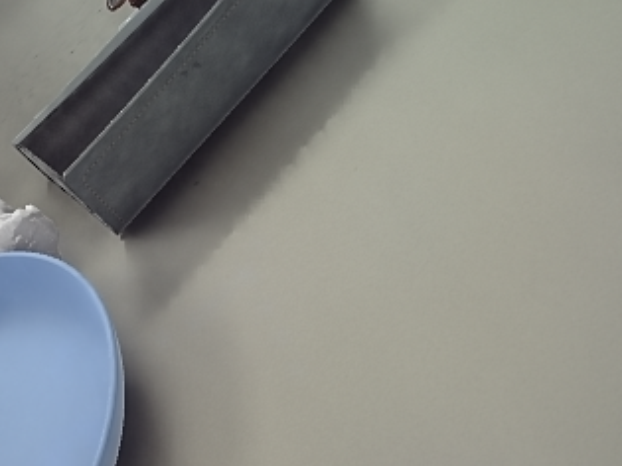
Query: the depth at the grey glasses case @ (198, 68)? Use millimetres.
Result: That's 502 mm.
Query: the depth at the spot at pixel (218, 273)? Use millimetres.
Result: That's 483 mm.
Query: the depth at the spot at pixel (494, 60)? Use millimetres.
Result: That's 474 mm.
Query: the depth at the spot at pixel (374, 239)? Use millimetres.
Result: That's 451 mm.
Query: the depth at the spot at pixel (575, 243)? Use millimetres.
Result: That's 406 mm.
Query: the depth at the spot at pixel (184, 182)? Use millimetres.
Result: That's 527 mm.
Query: What's the z-distance of the spot at pixel (257, 119) from the camera? Use millimetres.
Result: I'd estimate 527 mm.
